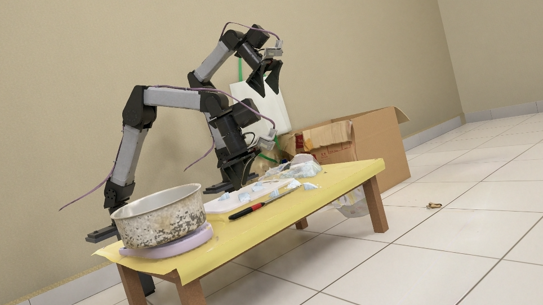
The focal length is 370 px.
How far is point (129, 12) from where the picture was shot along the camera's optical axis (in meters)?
1.52

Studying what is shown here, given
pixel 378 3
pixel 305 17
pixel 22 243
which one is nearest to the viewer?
pixel 22 243

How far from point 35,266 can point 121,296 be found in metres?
0.32

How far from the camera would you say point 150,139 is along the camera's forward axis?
152.5cm

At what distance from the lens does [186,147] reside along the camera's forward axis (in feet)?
5.30

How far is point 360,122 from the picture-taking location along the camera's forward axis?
1.62 meters

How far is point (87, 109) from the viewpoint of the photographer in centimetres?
139.5

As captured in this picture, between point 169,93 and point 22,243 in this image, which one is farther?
point 22,243

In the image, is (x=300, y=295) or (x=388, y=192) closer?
(x=300, y=295)

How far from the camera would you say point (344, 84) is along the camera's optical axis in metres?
2.23

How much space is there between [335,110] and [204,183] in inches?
37.32

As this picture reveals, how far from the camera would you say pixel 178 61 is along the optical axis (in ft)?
5.34

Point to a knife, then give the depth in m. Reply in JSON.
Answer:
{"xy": [260, 205], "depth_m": 0.953}

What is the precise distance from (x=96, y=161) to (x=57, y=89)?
0.30 metres

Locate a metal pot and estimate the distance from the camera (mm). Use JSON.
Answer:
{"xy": [159, 228], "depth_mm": 715}

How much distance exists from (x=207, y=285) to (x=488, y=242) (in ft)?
2.66

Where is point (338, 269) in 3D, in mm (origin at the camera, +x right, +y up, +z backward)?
(186, -327, -1024)

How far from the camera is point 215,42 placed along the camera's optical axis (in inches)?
68.63

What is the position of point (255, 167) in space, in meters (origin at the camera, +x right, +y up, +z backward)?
(-0.080, -0.074, -1.813)
